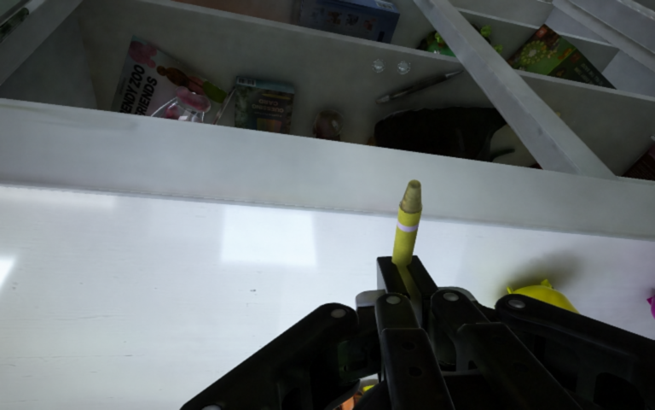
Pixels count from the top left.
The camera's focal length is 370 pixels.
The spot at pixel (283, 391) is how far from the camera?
91 millimetres
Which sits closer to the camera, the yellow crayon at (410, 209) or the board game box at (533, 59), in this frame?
the yellow crayon
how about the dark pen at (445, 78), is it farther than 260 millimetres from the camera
yes
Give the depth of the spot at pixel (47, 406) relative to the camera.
353 millimetres
